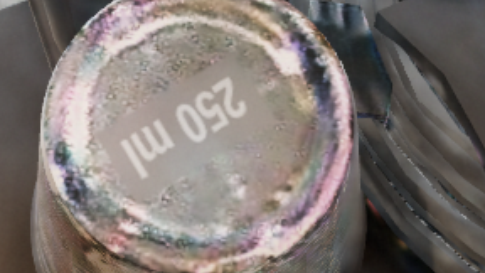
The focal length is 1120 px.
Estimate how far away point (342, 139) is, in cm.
19.3
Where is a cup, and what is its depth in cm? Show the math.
Position in the image: (228, 182)
Opposite edges: (37, 175), (358, 145)
Size in the image = √((358 - 37)² + (175 - 145)²) = 322 px
Actual size ≈ 5.6 cm
Depth = focal length × actual size / size in the image = 1120 × 5.6 / 322 = 19.5 cm
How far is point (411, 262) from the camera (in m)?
0.260
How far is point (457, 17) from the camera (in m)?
0.264
